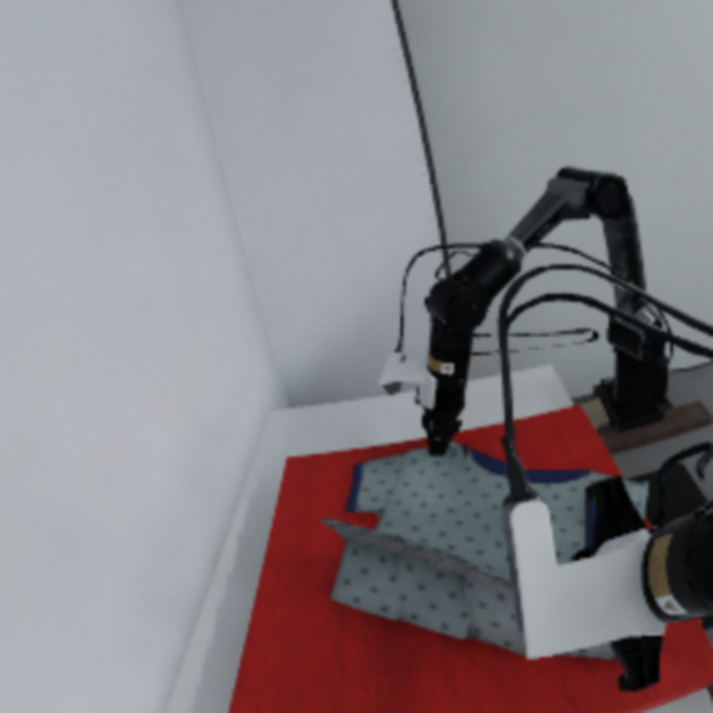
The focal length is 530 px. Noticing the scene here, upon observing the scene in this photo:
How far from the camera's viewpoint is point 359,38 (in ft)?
2.93

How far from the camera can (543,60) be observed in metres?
0.97

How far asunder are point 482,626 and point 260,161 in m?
0.92

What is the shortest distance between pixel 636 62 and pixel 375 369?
0.95m

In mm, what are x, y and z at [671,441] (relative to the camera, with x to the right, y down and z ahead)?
(547, 172, 811)

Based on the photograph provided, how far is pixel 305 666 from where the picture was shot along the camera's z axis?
50.0 cm

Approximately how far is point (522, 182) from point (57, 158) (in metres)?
0.96

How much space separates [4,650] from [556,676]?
0.48 metres

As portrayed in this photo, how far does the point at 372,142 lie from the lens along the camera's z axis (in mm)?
994

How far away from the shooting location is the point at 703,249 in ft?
3.82

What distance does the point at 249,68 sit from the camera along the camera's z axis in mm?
926

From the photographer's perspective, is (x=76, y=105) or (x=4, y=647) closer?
(x=4, y=647)

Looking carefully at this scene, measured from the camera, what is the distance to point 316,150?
1005mm

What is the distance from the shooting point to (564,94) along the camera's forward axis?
1.01 metres

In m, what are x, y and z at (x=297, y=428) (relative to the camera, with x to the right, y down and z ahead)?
(-0.116, 0.146, 1.056)

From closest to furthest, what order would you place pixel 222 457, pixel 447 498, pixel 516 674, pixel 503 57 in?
pixel 516 674 → pixel 447 498 → pixel 222 457 → pixel 503 57

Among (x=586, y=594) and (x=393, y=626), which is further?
(x=393, y=626)
